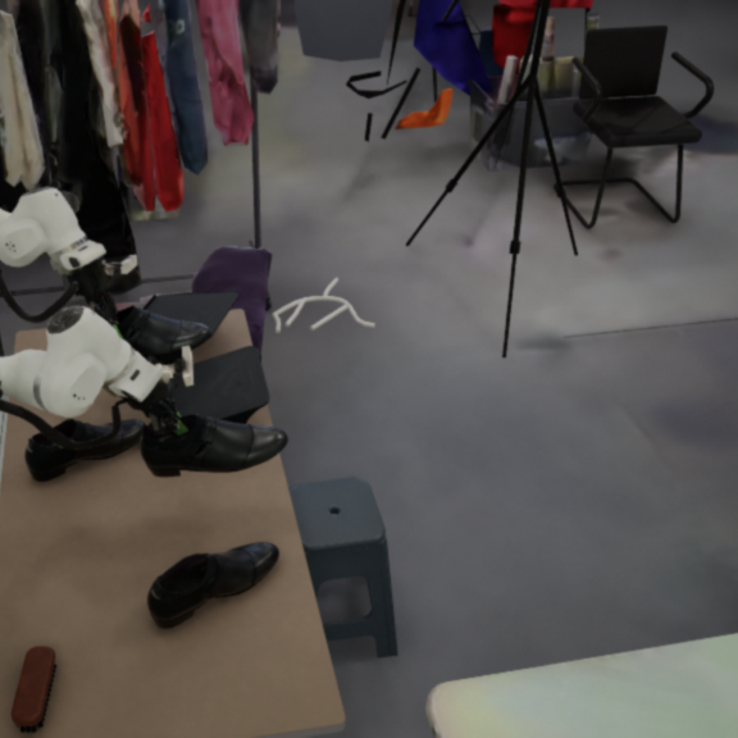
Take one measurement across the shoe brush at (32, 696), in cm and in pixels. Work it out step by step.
True size ~ 14.1 cm
Endpoints: (23, 732), (45, 645)
Size in the image = sqrt((45 - 23)**2 + (732 - 645)**2) = 90 px
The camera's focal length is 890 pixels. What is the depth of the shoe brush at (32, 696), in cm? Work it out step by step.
Depth = focal length * true size / size in the image = 890 * 14.1 / 90 = 139.4 cm
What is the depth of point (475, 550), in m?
2.835
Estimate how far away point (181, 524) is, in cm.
177.5
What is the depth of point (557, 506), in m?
2.974
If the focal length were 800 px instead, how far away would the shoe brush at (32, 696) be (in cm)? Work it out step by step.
Depth = focal length * true size / size in the image = 800 * 14.1 / 90 = 125.3 cm
